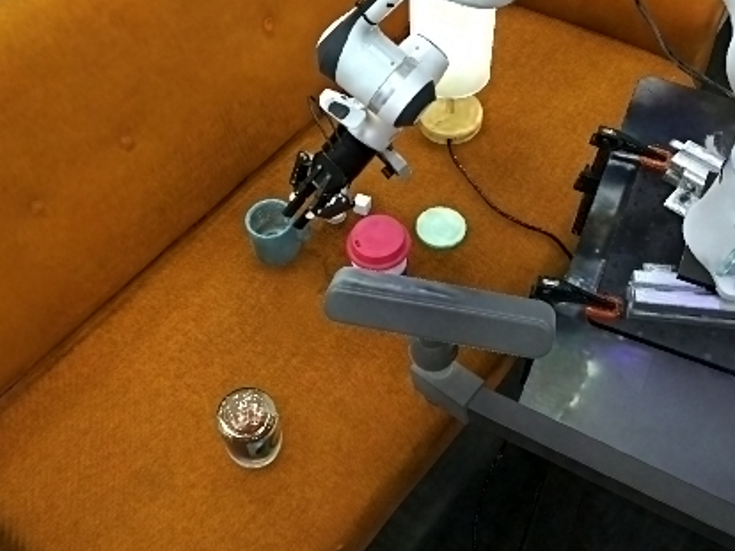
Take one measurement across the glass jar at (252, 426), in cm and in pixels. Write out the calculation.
Real size: about 8.1 cm
Endpoints: (222, 437), (278, 418)
Apparent size = sqrt((278 - 222)^2 + (437 - 418)^2) = 59 px
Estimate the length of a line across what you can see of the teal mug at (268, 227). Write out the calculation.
Real size: about 11.2 cm
Endpoints: (249, 210), (297, 254)
Apparent size = sqrt((297 - 249)^2 + (254 - 210)^2) = 65 px
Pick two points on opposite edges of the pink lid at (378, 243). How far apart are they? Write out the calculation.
Real size: about 9.6 cm
Endpoints: (346, 243), (411, 243)
Apparent size = 411 - 346 = 65 px
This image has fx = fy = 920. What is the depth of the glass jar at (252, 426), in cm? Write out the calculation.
Depth = focal length * real size / apparent size = 920 * 8.1 / 59 = 126.3 cm
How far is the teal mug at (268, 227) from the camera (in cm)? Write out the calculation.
Depth = focal length * real size / apparent size = 920 * 11.2 / 65 = 158.5 cm
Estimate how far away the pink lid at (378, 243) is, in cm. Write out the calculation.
Depth = focal length * real size / apparent size = 920 * 9.6 / 65 = 135.9 cm
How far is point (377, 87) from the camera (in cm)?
129.4
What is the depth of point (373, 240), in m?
1.36
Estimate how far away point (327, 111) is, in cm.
139.6
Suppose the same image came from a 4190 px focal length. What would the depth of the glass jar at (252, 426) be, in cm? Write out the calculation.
Depth = focal length * real size / apparent size = 4190 * 8.1 / 59 = 575.2 cm
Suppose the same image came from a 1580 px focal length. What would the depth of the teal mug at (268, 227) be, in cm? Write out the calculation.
Depth = focal length * real size / apparent size = 1580 * 11.2 / 65 = 272.2 cm
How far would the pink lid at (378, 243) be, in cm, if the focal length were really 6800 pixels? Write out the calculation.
Depth = focal length * real size / apparent size = 6800 * 9.6 / 65 = 1004.3 cm
